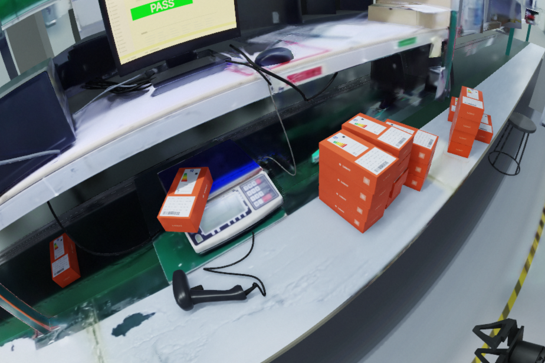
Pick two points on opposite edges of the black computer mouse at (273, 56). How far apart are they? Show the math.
True size ≈ 10.1 cm
Edge pixels: (254, 60), (293, 52)
Size in pixels = √((293 - 254)² + (60 - 52)²) = 40 px
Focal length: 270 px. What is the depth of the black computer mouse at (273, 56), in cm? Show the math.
Distance from the camera = focal length × true size / size in pixels = 270 × 10.1 / 40 = 68.2 cm
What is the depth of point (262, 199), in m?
0.76
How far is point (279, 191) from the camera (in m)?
0.92
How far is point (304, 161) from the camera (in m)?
1.04
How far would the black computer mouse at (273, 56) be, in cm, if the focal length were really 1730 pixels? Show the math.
Distance from the camera = focal length × true size / size in pixels = 1730 × 10.1 / 40 = 436.8 cm
